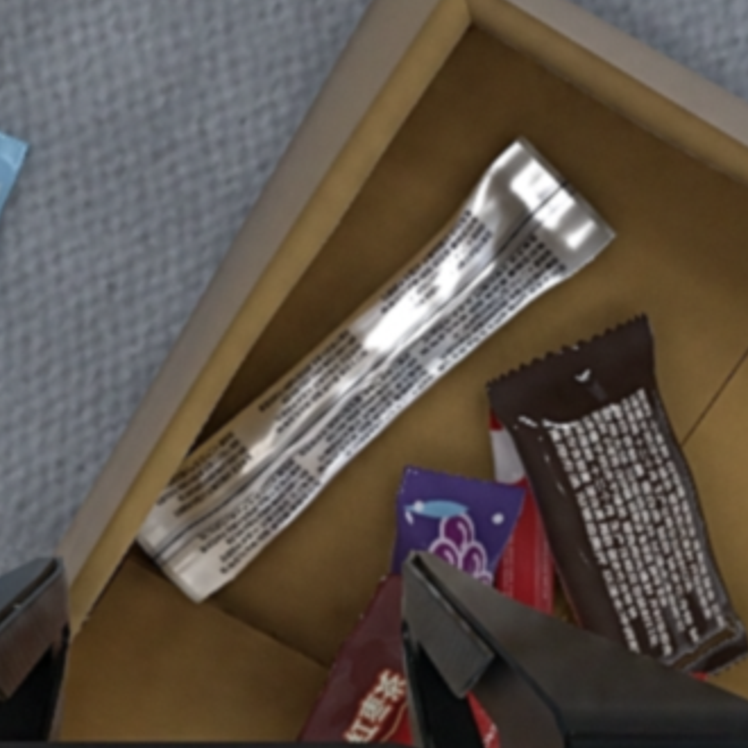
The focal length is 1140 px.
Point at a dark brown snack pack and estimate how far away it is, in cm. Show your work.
Location: (649, 592)
Endpoints: (544, 537), (697, 488)
Apparent size = √((697 − 544)² + (537 − 488)²) = 161 px
Physical size ≈ 4.4 cm
Distance = focal length × physical size / apparent size = 1140 × 4.4 / 161 = 31.2 cm
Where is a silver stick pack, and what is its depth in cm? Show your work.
Location: (313, 420)
Endpoints: (158, 566), (570, 183)
Apparent size = √((570 − 158)² + (566 − 183)²) = 563 px
Physical size ≈ 15.5 cm
Distance = focal length × physical size / apparent size = 1140 × 15.5 / 563 = 31.4 cm
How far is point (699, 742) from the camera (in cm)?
10.4
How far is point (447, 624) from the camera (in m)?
0.14
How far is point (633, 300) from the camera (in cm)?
31.4
